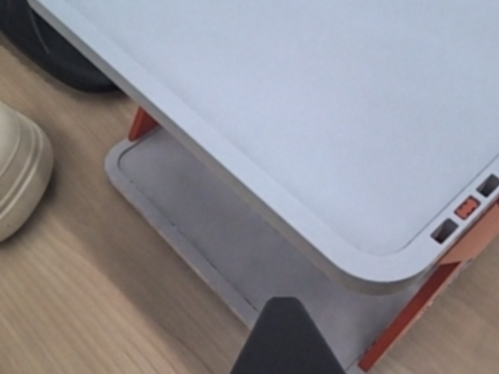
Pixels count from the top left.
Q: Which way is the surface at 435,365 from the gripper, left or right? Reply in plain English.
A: Should be right.
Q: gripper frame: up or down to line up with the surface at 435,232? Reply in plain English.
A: In the gripper's frame, the vertical direction toward the surface at 435,232 is down.
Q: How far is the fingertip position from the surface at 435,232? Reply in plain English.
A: Roughly 112 mm.
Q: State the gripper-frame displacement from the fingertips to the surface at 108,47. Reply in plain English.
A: Move 71 mm left, 2 mm up and 164 mm forward.
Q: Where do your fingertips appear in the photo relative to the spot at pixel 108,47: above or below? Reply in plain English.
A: In the photo, the fingertips are below the spot at pixel 108,47.
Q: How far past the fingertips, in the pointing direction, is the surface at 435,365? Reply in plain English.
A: Still 168 mm.
